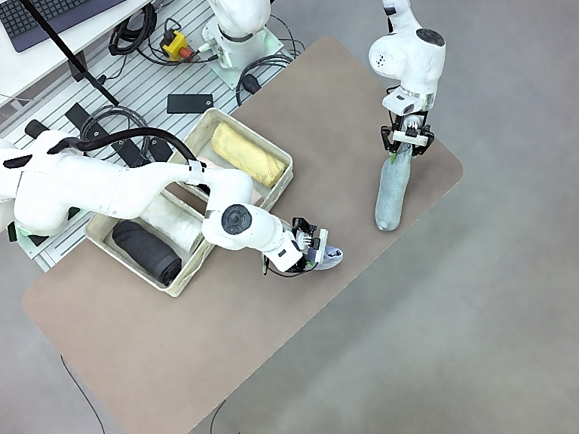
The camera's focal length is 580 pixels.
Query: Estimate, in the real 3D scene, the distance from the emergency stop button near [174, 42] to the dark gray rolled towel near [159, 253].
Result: 0.71 meters
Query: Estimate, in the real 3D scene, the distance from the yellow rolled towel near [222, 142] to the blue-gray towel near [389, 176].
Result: 0.47 meters
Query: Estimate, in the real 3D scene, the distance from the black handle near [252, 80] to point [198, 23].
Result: 0.30 meters
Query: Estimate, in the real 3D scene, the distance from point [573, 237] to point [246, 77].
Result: 1.62 meters
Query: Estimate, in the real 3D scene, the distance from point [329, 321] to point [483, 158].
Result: 1.01 meters
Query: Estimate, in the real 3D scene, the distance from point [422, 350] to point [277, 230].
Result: 1.39 meters
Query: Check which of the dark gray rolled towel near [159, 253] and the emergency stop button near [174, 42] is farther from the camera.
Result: the emergency stop button
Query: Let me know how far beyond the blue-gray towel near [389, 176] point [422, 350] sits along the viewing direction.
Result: 0.89 meters
